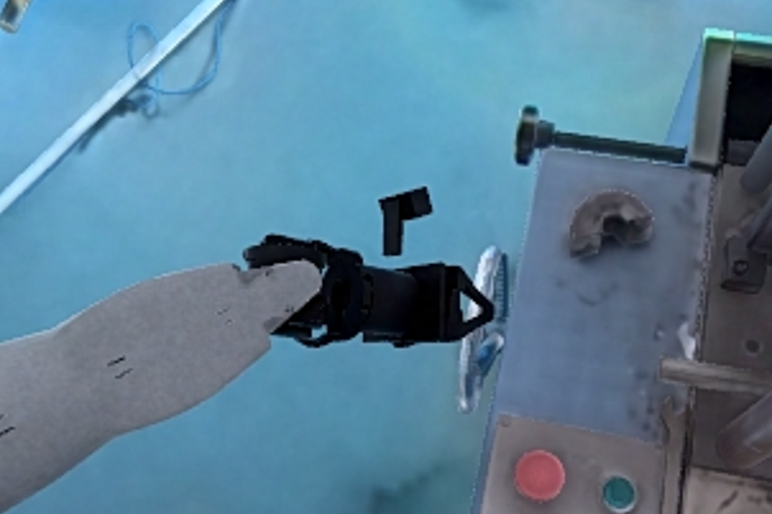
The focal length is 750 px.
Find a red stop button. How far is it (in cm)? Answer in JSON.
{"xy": [545, 474], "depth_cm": 59.4}
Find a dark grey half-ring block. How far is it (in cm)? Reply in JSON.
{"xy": [586, 236], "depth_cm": 66.2}
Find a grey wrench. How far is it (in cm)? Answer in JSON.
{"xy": [678, 428], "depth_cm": 62.8}
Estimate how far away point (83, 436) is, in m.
0.48
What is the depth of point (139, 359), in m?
0.49
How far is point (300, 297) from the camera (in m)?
0.54
